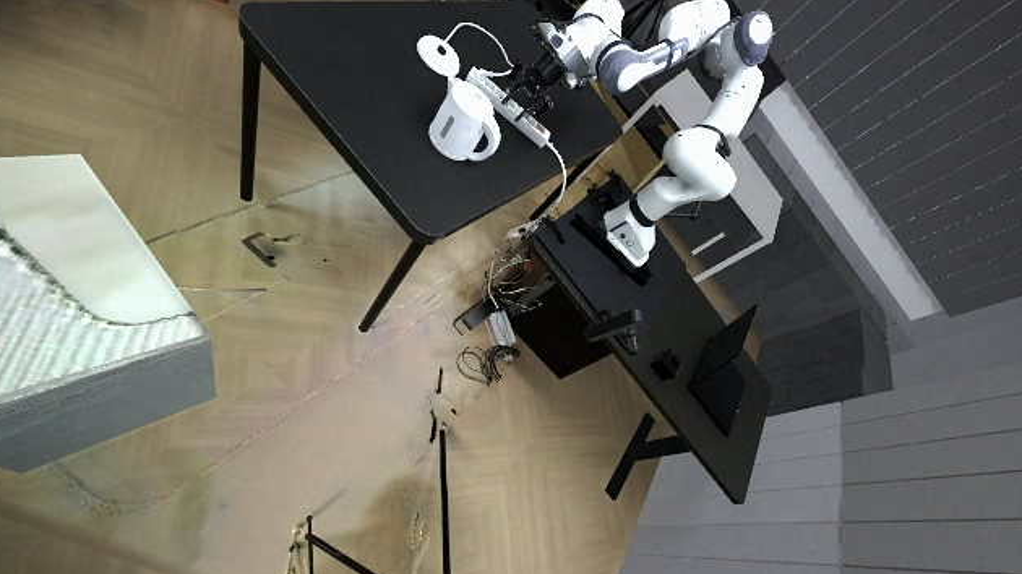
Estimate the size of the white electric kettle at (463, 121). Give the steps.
Physical size ~ 17.5 cm
Edge pixels: (438, 112), (499, 134)
Apparent size = sqrt((499 - 438)**2 + (134 - 112)**2) = 65 px
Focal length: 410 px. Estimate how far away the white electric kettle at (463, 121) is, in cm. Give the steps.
Distance = focal length * physical size / apparent size = 410 * 17.5 / 65 = 110.4 cm
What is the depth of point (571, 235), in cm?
137.5
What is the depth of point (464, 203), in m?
1.149
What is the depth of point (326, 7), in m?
1.108
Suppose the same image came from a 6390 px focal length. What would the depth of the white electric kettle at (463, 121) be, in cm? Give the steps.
Distance = focal length * physical size / apparent size = 6390 * 17.5 / 65 = 1720.4 cm
